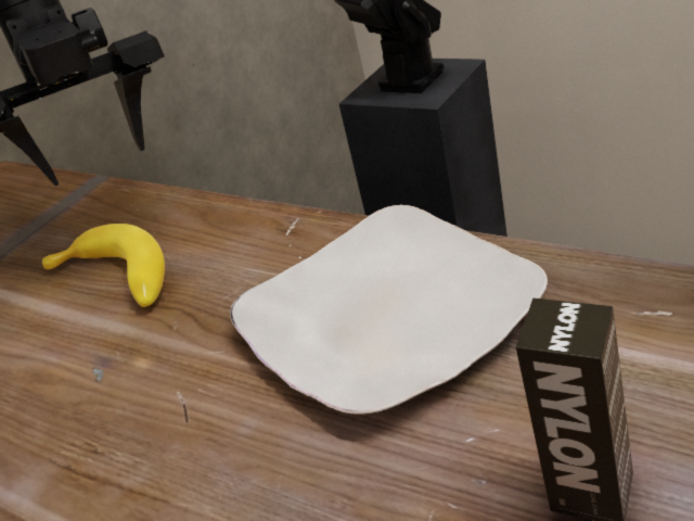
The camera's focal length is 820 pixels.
Check whether the distance from the camera to the white plate @ column 435, row 317 exceeds 10 inches.
yes

Give me the range from the camera to the black box @ column 568, row 370.
It's about 16.1 inches away.

From the spot at pixel column 95, row 368, how far is the yellow banana @ column 130, row 248?
It's about 5.4 inches.

